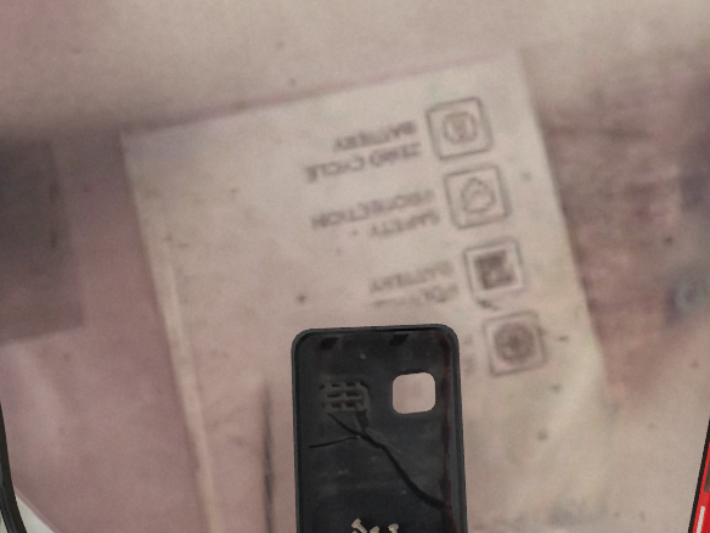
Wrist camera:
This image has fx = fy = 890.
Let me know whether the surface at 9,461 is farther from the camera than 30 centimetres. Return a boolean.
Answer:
False
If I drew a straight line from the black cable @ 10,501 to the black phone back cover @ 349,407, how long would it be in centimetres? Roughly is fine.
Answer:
10 centimetres
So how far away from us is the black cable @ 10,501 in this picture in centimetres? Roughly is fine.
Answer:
25 centimetres
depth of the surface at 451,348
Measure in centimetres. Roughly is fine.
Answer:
27 centimetres
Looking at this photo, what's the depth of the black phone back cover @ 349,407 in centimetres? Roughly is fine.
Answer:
26 centimetres
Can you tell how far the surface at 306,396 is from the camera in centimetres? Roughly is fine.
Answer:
26 centimetres
